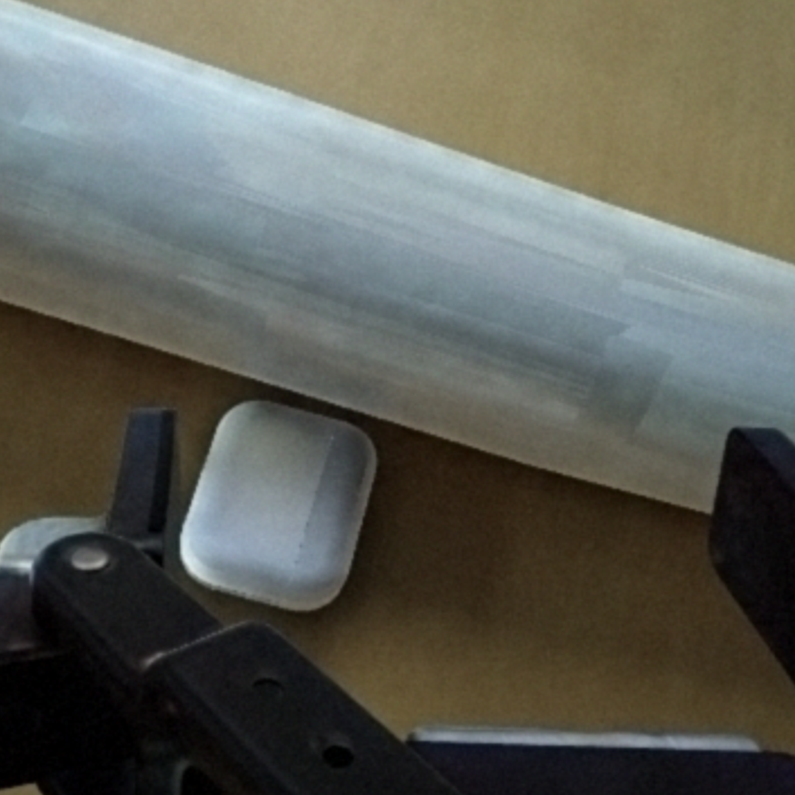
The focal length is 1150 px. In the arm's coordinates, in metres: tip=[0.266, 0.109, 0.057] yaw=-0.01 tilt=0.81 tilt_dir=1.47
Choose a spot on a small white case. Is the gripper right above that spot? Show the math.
Small white case: pixel (251, 530)
Where the gripper would land: (284, 634)
Error right in the picture ≈ -0.012 m
Error up in the picture ≈ 0.021 m
Picture right, in the arm's axes = (cos(yaw), sin(yaw)) = (cos(-0.01), sin(-0.01)) = (1.000, -0.010)
Picture up, in the arm's axes = (-sin(yaw), cos(yaw)) = (0.010, 1.000)
Move = error right × picture right + error up × picture up = -0.012 × (1.000, -0.010) + 0.021 × (0.010, 1.000) = (-0.012, 0.021) m
Goal = tip + move = (0.266, 0.109) + (-0.012, 0.021) = (0.254, 0.130) m
Distance to move = √((-0.012)² + 0.021²) = 0.024 m
Lined up (within 0.02 m)? 0.024 ≥ 0.02, so no
